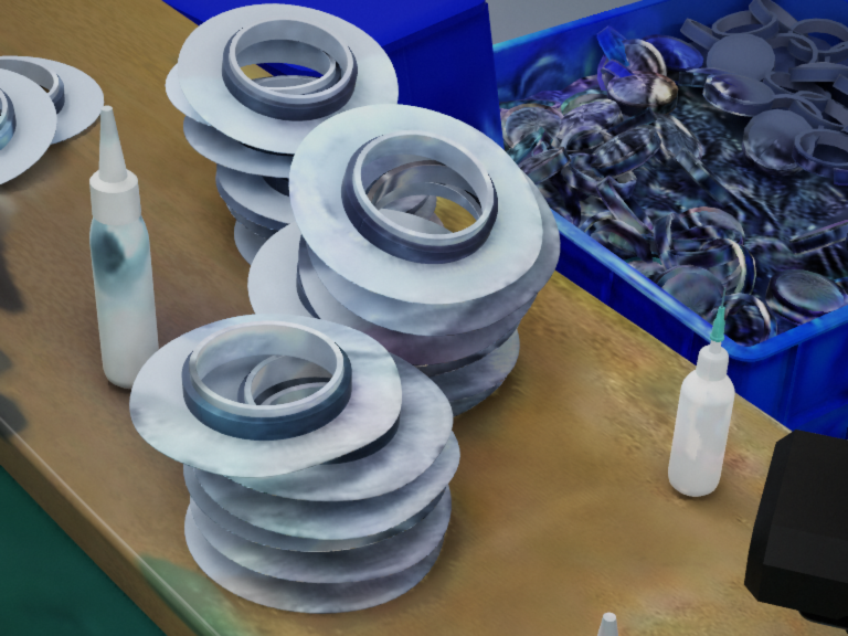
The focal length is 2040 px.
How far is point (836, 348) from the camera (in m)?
1.67
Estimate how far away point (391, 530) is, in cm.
82.7
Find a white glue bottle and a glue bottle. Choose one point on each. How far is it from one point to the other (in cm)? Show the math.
White glue bottle: pixel (692, 426), depth ≈ 87.9 cm
Glue bottle: pixel (124, 298), depth ≈ 91.4 cm
Difference across the image ≈ 25.7 cm
Depth difference = 91.4 - 87.9 = 3.5 cm
Total distance = √(difference across the image² + depth difference²) = √(25.7² + 3.5²) = 25.9 cm
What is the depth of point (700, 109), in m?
2.03
